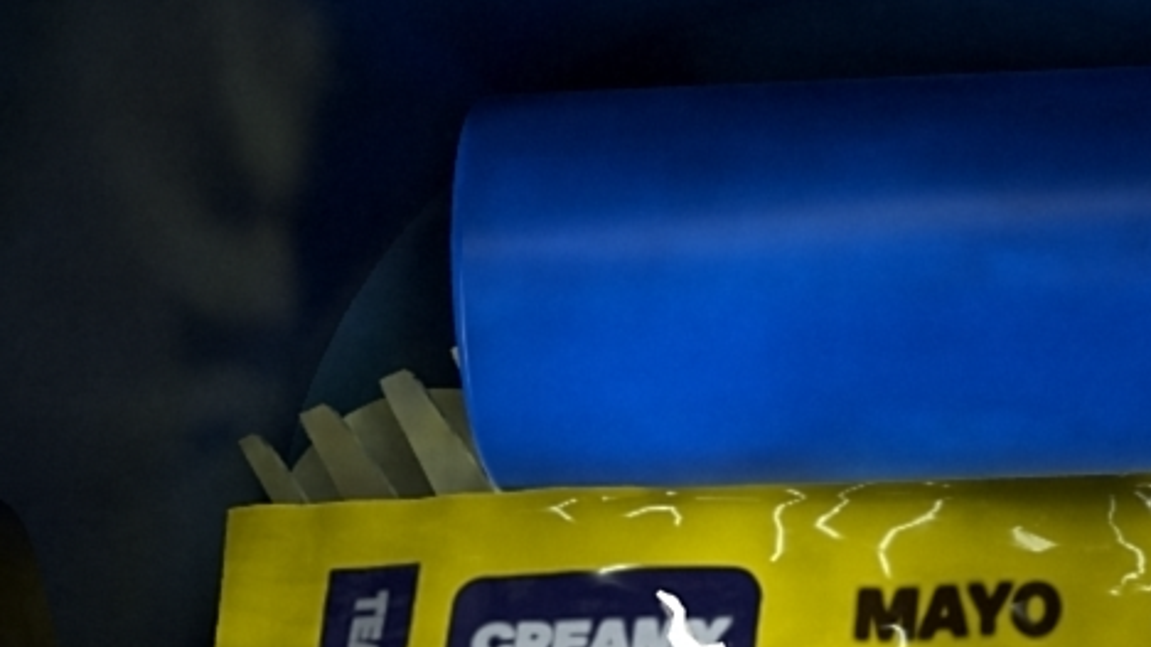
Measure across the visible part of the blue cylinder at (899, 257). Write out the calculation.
Physical span ≈ 2.9 cm
Edge pixels: (891, 76), (909, 481)
Apparent span = √((909 - 891)² + (481 - 76)²) = 405 px
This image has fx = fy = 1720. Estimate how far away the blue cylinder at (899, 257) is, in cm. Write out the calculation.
Depth = focal length × physical span / apparent span = 1720 × 2.9 / 405 = 12.3 cm
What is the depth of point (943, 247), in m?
0.11
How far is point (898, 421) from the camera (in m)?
0.12
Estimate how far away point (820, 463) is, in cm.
12.3
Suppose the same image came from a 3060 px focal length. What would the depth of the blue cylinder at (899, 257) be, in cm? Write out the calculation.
Depth = focal length × physical span / apparent span = 3060 × 2.9 / 405 = 21.9 cm
